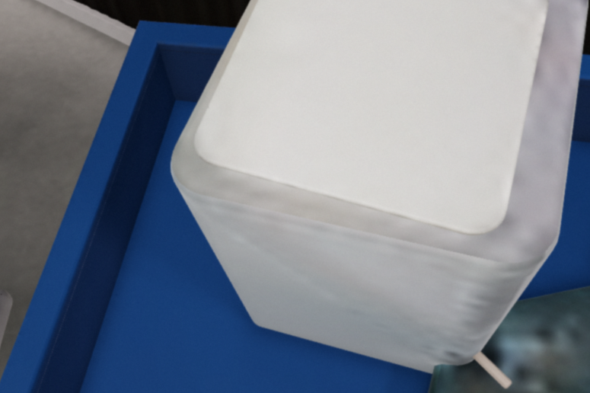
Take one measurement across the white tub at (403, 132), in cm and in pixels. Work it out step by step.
Physical span ≈ 12.6 cm
Edge pixels: (188, 119), (566, 181)
Apparent span = sqrt((566 - 188)^2 + (181 - 119)^2) = 383 px
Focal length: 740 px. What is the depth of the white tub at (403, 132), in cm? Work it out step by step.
Distance = focal length * physical span / apparent span = 740 * 12.6 / 383 = 24.3 cm
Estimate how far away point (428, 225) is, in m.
0.23
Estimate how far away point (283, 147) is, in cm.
25.2
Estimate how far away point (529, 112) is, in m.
0.25
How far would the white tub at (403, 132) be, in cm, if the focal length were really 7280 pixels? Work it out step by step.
Distance = focal length * physical span / apparent span = 7280 * 12.6 / 383 = 239.5 cm
